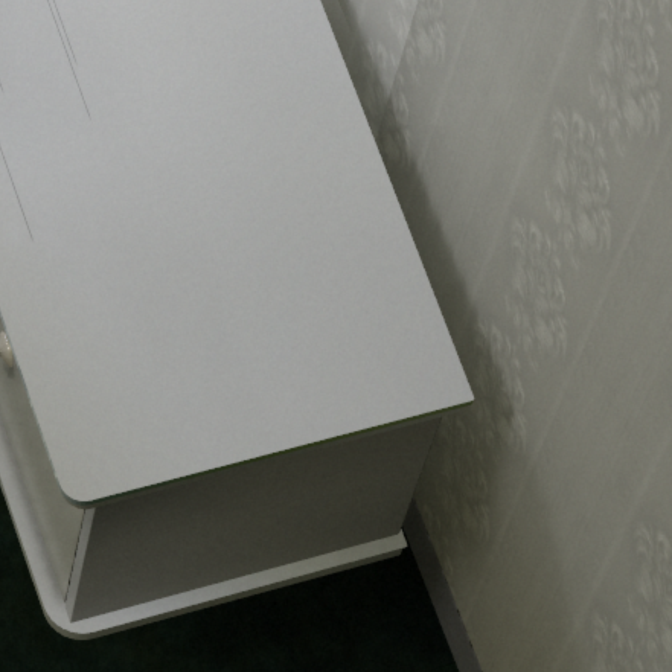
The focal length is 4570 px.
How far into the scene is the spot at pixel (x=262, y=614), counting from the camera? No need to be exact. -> 398 cm.
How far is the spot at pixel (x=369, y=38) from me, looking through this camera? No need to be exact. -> The camera is 376 cm from the spot at pixel (x=369, y=38).
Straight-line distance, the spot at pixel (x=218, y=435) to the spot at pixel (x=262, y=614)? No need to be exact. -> 45 cm
